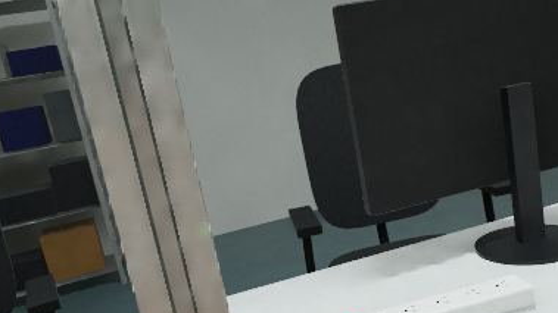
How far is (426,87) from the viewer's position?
3.100 feet

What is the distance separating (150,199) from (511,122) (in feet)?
2.78

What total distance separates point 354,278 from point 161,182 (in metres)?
0.82

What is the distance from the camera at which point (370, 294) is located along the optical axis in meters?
0.95

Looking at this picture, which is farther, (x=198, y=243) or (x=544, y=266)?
(x=544, y=266)

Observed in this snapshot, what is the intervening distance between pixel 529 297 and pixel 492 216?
1.00m

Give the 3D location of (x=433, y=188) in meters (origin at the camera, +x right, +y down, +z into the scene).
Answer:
(0.268, 0.056, 0.967)

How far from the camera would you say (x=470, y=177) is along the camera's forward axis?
0.98m

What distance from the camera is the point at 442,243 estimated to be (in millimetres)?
1127

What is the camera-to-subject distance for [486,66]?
38.15 inches

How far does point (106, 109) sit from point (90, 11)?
0.04 meters

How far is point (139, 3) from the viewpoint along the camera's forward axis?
9.69 inches

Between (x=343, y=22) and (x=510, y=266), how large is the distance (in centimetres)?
50.0

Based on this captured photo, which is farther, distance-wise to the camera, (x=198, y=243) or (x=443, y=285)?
(x=443, y=285)

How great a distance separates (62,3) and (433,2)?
2.614 ft

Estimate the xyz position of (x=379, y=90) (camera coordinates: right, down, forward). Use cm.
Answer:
(16.4, -10.7, 92.5)

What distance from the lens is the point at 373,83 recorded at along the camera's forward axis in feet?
3.02

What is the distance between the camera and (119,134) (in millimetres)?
249

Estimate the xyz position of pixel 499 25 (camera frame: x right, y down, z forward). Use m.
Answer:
(0.380, -0.225, 0.968)

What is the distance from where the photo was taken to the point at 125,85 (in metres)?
0.26
